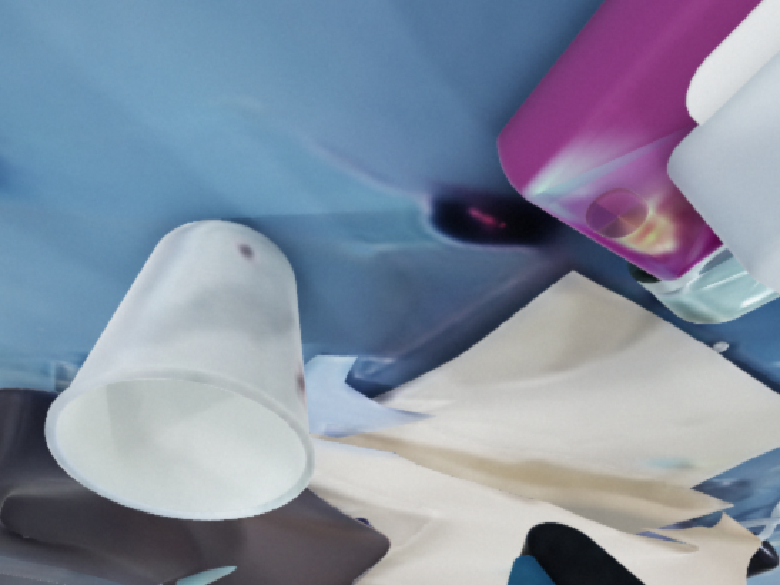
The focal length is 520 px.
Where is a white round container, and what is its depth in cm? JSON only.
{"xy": [217, 298], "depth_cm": 14.0}
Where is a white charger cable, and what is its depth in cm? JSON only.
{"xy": [779, 512], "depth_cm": 28.9}
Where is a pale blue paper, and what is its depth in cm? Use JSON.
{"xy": [322, 373], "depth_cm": 22.5}
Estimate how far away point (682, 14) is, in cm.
10.2
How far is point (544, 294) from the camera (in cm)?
18.9
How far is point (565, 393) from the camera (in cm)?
22.9
